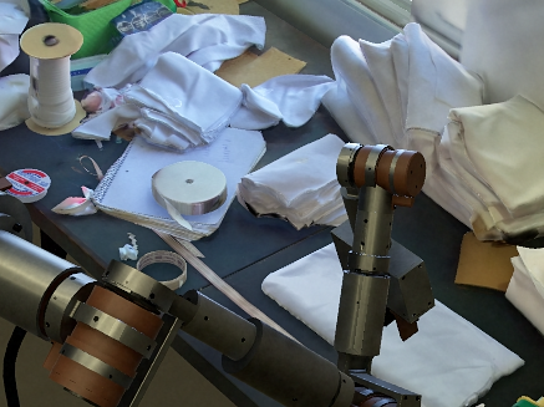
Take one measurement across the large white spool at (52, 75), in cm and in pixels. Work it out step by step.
Physical span ≈ 20.1 cm
Edges: (51, 22), (54, 135)
Span in the image = √((54 − 51)² + (135 − 22)²) = 113 px
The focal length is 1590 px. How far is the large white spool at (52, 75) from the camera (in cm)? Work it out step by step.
Depth = focal length × physical span ÷ span in the image = 1590 × 20.1 ÷ 113 = 282.8 cm
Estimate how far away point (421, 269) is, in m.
2.036
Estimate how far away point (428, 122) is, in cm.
264.3
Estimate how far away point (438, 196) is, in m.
2.678
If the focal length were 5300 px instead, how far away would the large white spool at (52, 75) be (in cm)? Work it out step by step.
Depth = focal length × physical span ÷ span in the image = 5300 × 20.1 ÷ 113 = 942.7 cm
